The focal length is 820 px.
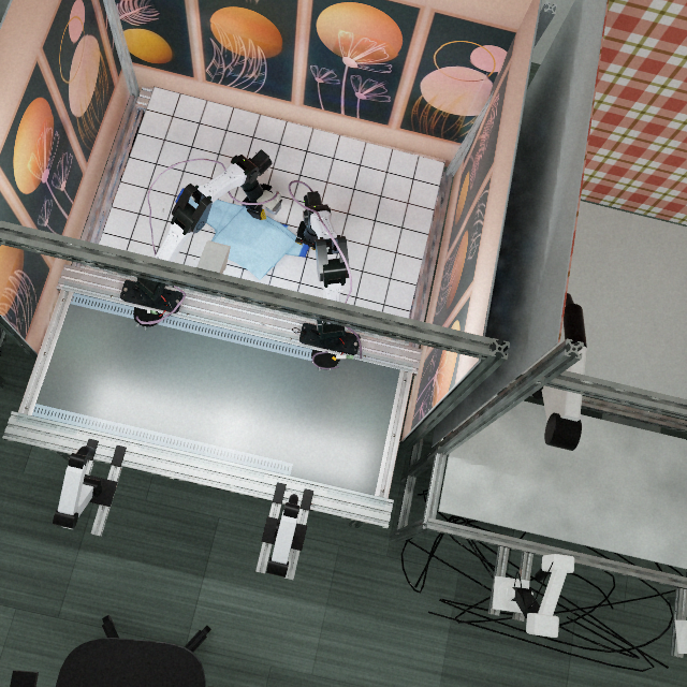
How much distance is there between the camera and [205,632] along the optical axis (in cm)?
312.9

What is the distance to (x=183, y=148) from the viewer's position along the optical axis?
2.924 meters

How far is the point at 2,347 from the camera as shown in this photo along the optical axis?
3.266 meters

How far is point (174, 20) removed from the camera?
261.4 centimetres

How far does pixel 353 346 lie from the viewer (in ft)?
9.024

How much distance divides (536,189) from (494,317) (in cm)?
36.4

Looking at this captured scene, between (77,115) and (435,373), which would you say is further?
(77,115)

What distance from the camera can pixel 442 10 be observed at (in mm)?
2311

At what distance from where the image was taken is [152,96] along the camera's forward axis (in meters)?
2.973

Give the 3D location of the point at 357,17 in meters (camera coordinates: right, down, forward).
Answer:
(0.043, -0.960, 2.415)

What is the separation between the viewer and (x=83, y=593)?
317.8 cm

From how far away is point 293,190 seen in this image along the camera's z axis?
2.920m

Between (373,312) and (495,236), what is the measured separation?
396 mm

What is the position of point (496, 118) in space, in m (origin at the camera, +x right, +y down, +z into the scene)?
(0.433, -0.637, 2.321)

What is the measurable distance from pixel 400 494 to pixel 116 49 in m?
2.009

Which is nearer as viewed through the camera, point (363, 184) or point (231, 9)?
point (231, 9)

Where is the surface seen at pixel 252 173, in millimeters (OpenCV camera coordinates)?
(-287, -539, 2597)

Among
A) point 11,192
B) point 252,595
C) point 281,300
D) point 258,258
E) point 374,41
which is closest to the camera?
point 281,300

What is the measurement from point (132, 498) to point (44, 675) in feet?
2.349

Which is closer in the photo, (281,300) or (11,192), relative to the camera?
(281,300)

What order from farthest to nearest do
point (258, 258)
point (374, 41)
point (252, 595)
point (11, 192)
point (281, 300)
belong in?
point (252, 595), point (258, 258), point (374, 41), point (11, 192), point (281, 300)

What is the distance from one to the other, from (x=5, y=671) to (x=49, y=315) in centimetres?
139.6

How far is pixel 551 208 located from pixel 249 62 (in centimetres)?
130.4
